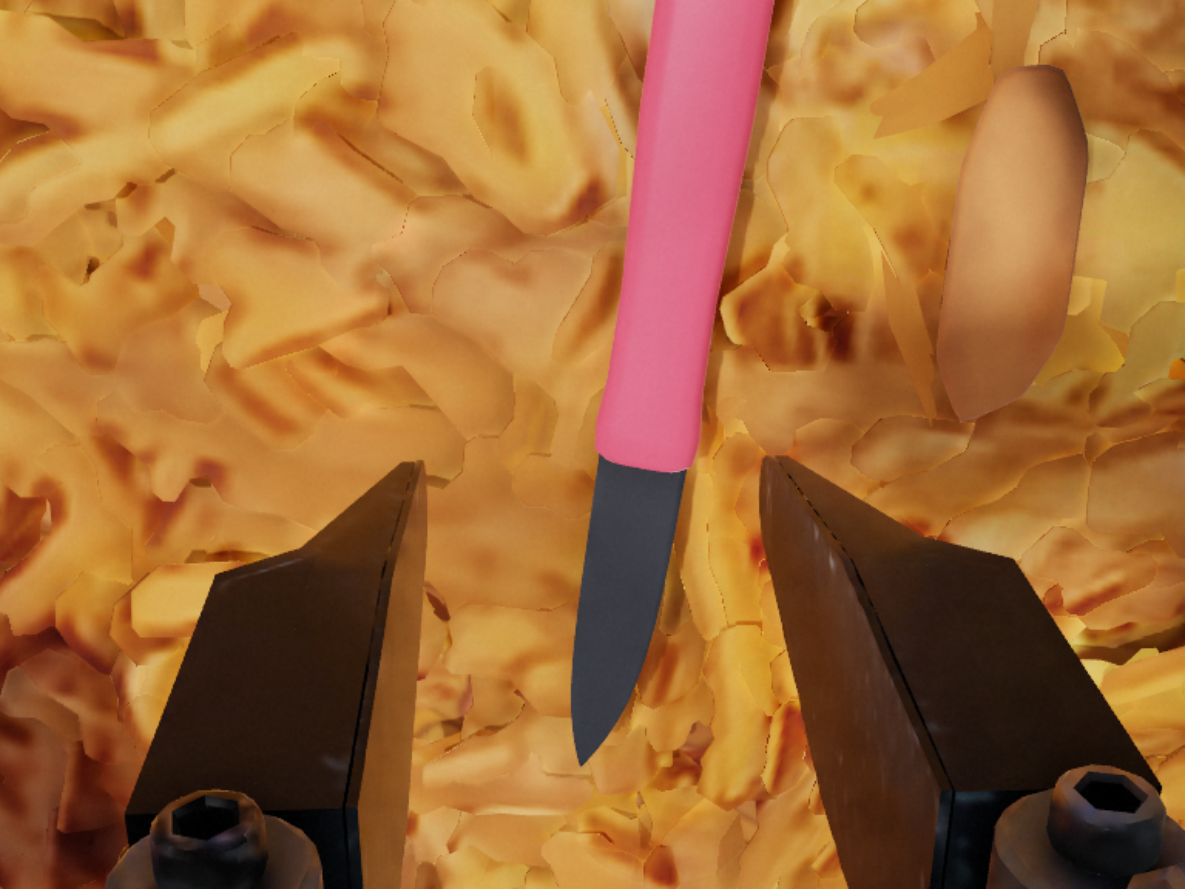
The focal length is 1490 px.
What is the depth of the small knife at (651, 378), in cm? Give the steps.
Physical span ≈ 1.6 cm
Endpoints: (608, 371), (703, 387)
Span in the image = √((703 − 608)² + (387 − 371)²) = 96 px
Distance = focal length × physical span / span in the image = 1490 × 1.6 / 96 = 24.8 cm
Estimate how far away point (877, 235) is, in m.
0.25
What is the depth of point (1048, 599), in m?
0.26
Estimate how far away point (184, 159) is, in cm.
25.5
